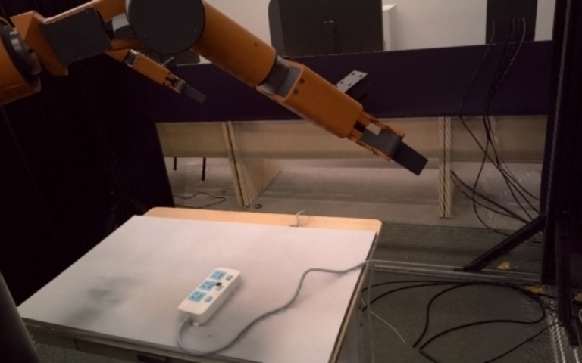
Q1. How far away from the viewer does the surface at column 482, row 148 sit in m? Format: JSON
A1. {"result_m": 2.25}

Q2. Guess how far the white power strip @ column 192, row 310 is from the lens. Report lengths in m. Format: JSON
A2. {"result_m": 1.03}

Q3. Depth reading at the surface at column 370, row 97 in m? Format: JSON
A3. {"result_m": 2.37}

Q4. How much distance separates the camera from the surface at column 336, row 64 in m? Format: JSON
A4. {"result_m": 2.35}

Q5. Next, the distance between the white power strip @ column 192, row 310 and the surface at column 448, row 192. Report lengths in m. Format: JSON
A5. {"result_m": 1.77}

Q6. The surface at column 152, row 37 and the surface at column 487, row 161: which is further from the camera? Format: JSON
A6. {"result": "surface at column 487, row 161"}

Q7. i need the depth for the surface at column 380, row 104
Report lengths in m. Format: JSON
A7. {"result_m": 2.36}

